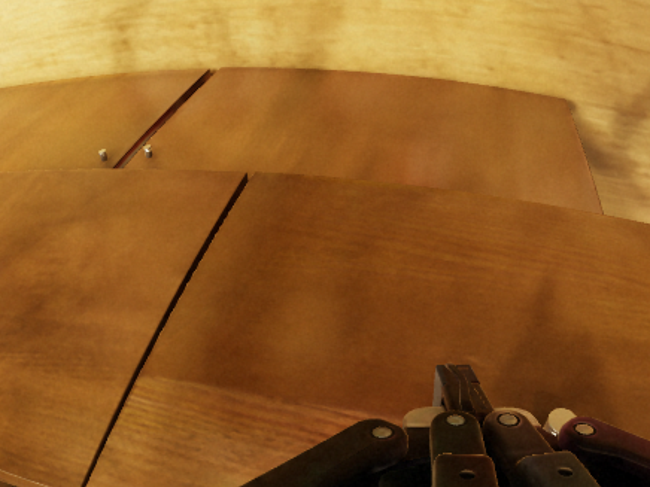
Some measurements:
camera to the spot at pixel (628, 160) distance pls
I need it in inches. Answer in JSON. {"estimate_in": 39.6}
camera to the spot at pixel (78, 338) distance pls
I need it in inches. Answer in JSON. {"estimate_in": 9.4}
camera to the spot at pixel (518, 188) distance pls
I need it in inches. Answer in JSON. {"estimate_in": 27.9}
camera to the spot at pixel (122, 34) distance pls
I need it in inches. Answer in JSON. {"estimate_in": 42.9}
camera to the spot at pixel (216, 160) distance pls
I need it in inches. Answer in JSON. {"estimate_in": 30.9}
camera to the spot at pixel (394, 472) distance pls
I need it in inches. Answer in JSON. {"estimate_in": 4.3}
